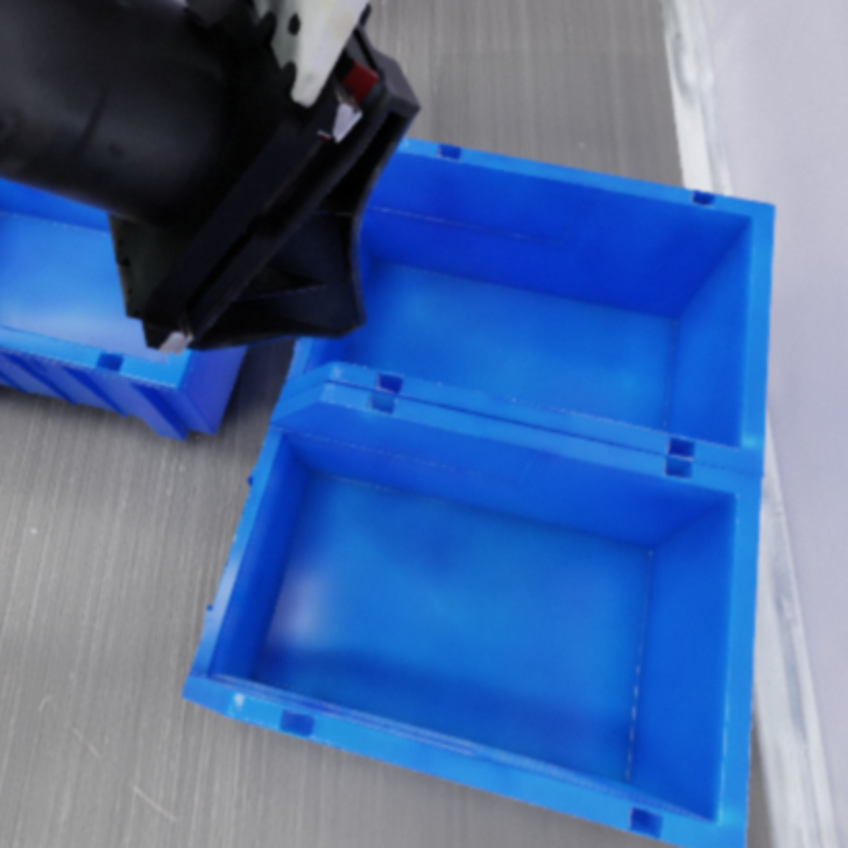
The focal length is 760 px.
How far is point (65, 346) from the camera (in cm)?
36.9
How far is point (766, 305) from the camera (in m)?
0.371
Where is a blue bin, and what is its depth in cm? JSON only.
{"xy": [451, 644], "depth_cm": 41.4}
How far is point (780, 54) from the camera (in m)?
0.501
